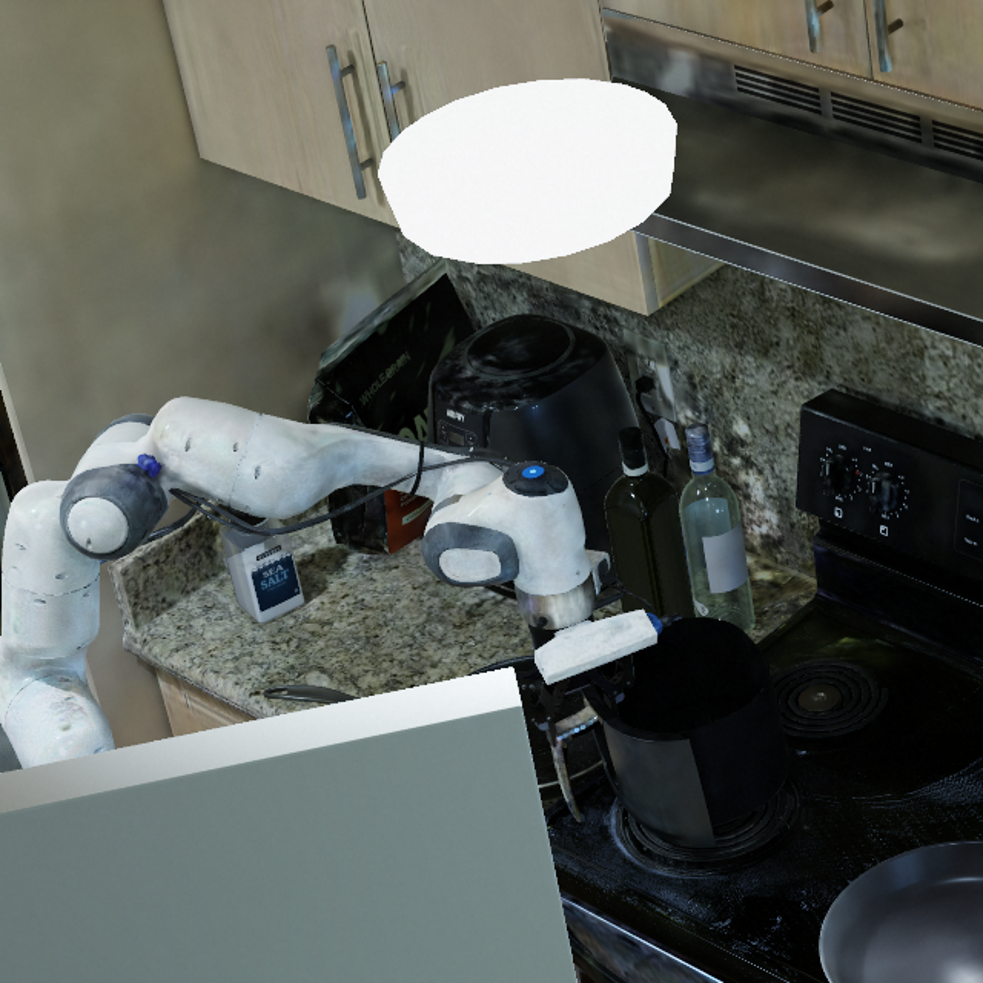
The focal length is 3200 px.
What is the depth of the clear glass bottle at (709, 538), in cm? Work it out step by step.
Physical span: about 7.7 cm
Edge pixels: (683, 542), (743, 534)
Apparent span = sqrt((743 - 683)^2 + (542 - 534)^2) = 61 px
Depth = focal length * physical span / apparent span = 3200 * 7.7 / 61 = 403.9 cm
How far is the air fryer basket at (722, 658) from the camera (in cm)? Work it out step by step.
Physical span: about 28.0 cm
Edge pixels: (577, 821), (770, 675)
Apparent span = sqrt((770 - 577)^2 + (821 - 675)^2) = 242 px
Depth = focal length * physical span / apparent span = 3200 * 28.0 / 242 = 370.2 cm
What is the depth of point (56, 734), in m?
3.630
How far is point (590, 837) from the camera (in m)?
3.778
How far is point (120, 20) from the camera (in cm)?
407.2
